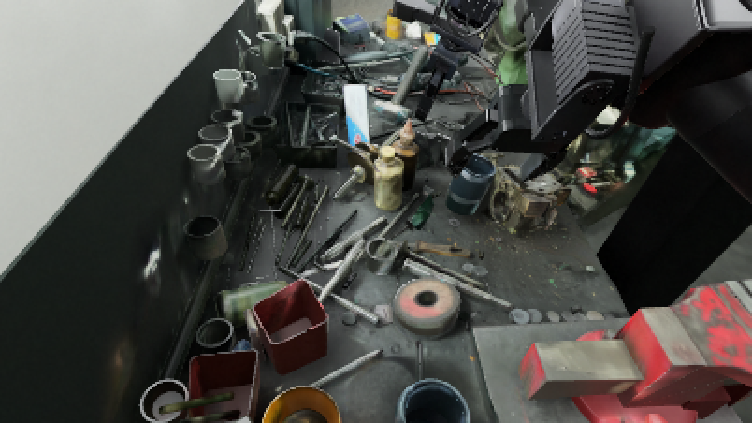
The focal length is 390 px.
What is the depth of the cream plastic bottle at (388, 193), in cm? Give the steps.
True size ≈ 9.6 cm
Edge pixels: (388, 162), (388, 211)
Size in pixels = 211 - 162 = 49 px
Depth = focal length · true size / size in pixels = 390 · 9.6 / 49 = 76.4 cm
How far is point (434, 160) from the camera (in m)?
0.869
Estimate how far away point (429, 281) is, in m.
0.606
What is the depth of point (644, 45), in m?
0.266
